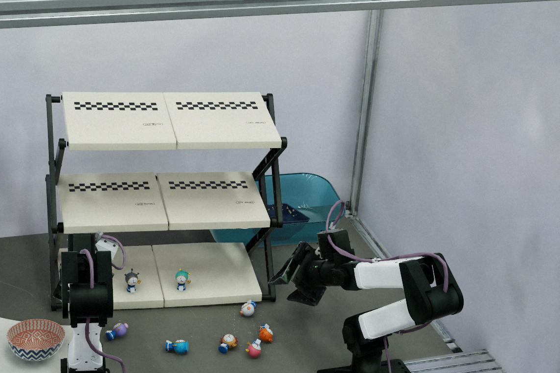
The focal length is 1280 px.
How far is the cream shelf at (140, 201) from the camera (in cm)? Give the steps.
True size ≈ 53.0 cm
Edge pixels: (47, 201), (281, 201)
Size in the image = 281 - 47 = 234 px
Depth = focal length · true size / size in the image = 1280 · 53.0 / 234 = 289.9 cm
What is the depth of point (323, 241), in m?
2.72
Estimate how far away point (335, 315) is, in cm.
296.6
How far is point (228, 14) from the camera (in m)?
1.87
